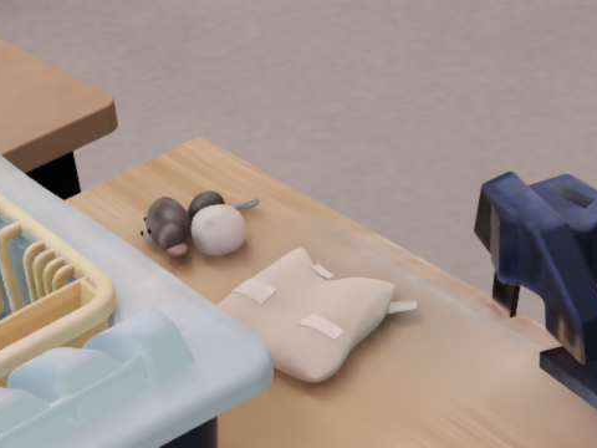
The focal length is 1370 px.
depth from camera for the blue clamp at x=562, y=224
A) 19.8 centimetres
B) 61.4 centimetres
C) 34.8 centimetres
B
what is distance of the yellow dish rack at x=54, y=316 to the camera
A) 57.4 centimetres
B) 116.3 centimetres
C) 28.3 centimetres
A
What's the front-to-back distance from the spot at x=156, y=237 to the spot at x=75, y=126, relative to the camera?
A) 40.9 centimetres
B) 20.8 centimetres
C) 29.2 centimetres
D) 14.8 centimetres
B
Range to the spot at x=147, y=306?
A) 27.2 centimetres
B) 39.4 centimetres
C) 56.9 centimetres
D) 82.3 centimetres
C
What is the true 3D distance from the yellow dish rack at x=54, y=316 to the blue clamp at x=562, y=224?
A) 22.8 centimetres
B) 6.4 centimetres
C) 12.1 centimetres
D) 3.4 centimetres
A
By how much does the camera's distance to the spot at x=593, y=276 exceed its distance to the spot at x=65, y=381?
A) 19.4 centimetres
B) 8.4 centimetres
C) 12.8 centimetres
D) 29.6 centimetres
C
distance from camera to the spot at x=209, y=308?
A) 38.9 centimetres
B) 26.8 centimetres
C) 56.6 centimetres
C
